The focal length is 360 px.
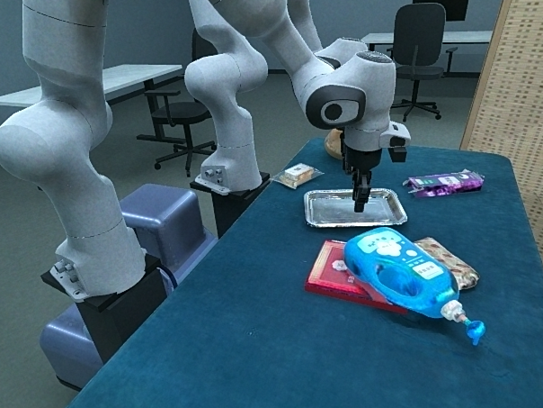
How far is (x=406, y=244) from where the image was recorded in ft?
2.365

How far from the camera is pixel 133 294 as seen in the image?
77.7cm

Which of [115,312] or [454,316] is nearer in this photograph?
[454,316]

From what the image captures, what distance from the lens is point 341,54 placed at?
0.894m

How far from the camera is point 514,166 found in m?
1.406

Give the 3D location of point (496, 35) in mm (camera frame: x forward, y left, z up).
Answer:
(1301, -807, 602)

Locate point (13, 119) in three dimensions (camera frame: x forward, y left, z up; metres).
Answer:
(0.536, 0.384, 0.125)

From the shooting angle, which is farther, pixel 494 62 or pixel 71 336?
pixel 494 62

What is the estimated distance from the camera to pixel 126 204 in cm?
104.1

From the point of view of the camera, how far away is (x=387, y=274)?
0.686 m

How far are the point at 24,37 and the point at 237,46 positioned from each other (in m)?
0.539

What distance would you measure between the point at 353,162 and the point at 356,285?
0.257 metres

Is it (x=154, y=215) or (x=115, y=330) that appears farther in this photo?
(x=154, y=215)

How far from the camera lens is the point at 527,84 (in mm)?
1280

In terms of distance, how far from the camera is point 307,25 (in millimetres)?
976

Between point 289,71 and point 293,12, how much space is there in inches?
11.60

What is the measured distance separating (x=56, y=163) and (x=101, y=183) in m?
0.113
